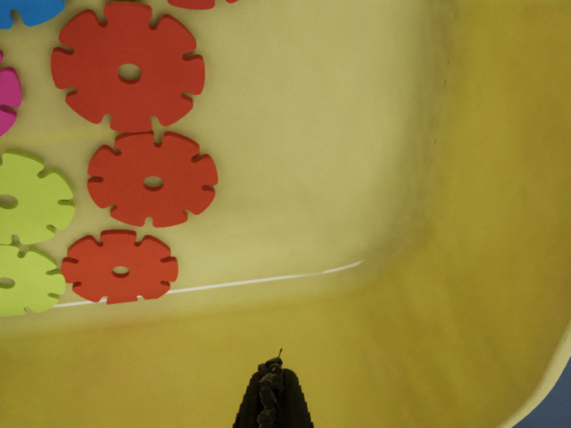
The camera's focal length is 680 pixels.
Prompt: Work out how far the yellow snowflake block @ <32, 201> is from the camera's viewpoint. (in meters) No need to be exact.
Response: 0.17 m

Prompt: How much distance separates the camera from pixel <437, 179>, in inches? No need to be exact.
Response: 7 in

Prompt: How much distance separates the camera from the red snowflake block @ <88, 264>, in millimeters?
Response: 195 mm

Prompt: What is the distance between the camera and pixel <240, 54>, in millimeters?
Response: 153 mm

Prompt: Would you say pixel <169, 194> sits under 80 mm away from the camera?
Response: no

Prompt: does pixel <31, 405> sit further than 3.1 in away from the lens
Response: yes

